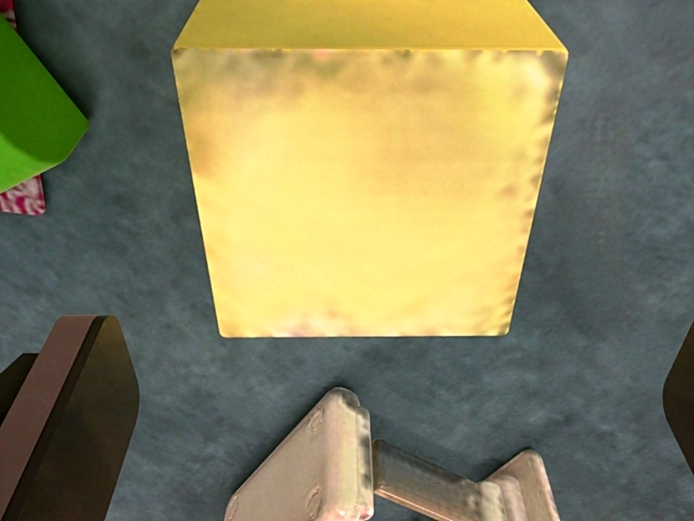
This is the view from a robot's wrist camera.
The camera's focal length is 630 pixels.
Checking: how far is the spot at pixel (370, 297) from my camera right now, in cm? The depth is 14.3 centimeters.
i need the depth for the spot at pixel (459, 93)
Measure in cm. The depth is 11.3 centimeters.
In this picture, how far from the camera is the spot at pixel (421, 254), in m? Around 0.136 meters.
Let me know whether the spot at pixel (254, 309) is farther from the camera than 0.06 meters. Yes
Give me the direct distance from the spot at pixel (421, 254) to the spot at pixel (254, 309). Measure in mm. They're about 41 millimeters apart.
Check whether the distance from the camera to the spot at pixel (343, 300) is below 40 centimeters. Yes
